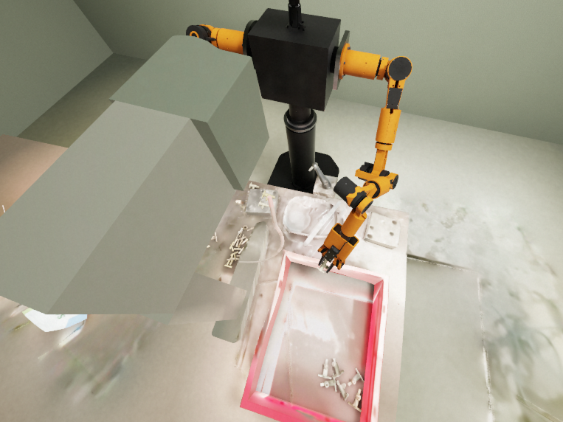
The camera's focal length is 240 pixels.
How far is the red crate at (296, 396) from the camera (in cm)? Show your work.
True span ≈ 40.6 cm
Edges: (260, 333), (382, 365)
Span in the image = √((382 - 260)² + (365 - 333)²) = 126 px
Distance from the camera = focal length × true span / span in the image = 240 × 40.6 / 126 = 77.3 cm
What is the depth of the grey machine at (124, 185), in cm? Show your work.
True span ≈ 44.0 cm
Edges: (92, 314), (158, 50)
Span in the image = √((158 - 92)² + (314 - 50)²) = 272 px
Distance from the camera = focal length × true span / span in the image = 240 × 44.0 / 272 = 38.8 cm
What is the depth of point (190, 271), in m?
0.492
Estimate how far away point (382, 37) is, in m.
2.000
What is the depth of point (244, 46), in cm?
84.2
